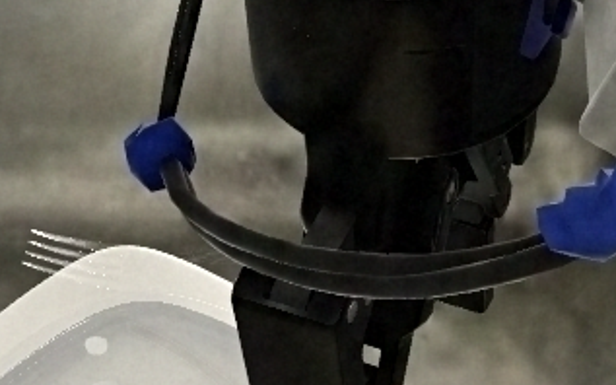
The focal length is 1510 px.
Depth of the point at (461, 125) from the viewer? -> 0.338 metres
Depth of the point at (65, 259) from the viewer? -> 0.636 metres
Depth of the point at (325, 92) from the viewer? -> 0.335 metres
